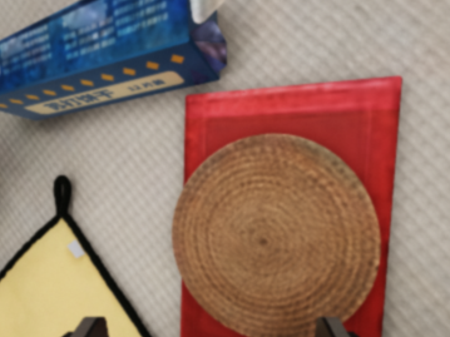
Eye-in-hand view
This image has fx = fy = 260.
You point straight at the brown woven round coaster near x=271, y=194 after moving 4.1 cm right and 3.1 cm up.
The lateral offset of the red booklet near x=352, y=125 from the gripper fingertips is 9.4 cm right.
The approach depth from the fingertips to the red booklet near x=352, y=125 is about 9.8 cm.
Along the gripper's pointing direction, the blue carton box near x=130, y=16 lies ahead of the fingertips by 11.6 cm.
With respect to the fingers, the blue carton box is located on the left.
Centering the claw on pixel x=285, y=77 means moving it 5.3 cm right and 11.5 cm up.
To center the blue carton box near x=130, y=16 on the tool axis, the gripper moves 5.7 cm left and 14.9 cm up.
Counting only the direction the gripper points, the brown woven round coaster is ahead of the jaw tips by 9.6 cm.
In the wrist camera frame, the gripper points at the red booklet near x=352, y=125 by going up.
